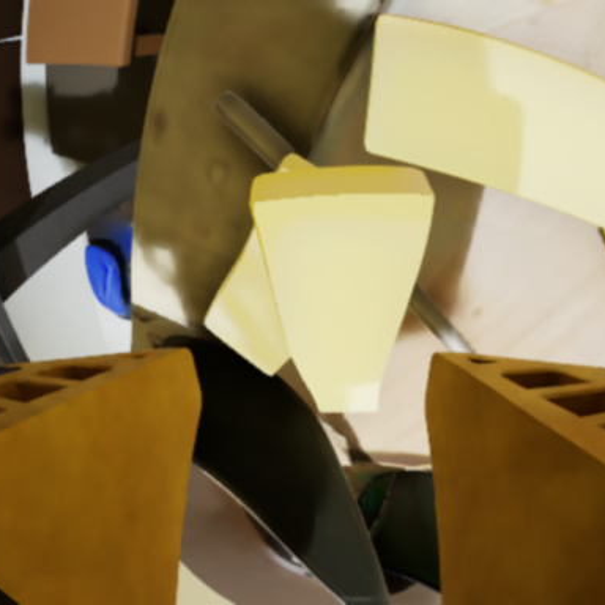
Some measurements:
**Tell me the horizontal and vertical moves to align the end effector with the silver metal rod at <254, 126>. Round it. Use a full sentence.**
Aligning the claw with the silver metal rod at <254, 126> in the gripper's frame takes 1 centimeter left and 5 centimeters up.

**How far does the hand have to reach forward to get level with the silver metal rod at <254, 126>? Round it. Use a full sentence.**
The forward distance from the fingertips along the gripper's pointing direction to the silver metal rod at <254, 126> is 3 centimeters.

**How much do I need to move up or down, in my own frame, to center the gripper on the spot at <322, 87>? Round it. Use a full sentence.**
In the gripper frame, the vertical correction needed to align with the spot at <322, 87> is 6 centimeters up.

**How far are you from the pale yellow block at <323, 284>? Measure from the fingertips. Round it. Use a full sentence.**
Measured at the fingertips, my distance to the pale yellow block at <323, 284> is 2 centimeters.

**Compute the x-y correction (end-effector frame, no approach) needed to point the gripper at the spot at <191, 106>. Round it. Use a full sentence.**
Aligning the claw with the spot at <191, 106> in the gripper's frame takes 4 centimeters left and 6 centimeters up.

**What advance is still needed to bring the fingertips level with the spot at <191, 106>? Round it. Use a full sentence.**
Along the gripper's pointing direction, the spot at <191, 106> lies ahead of the fingertips by 4 centimeters.

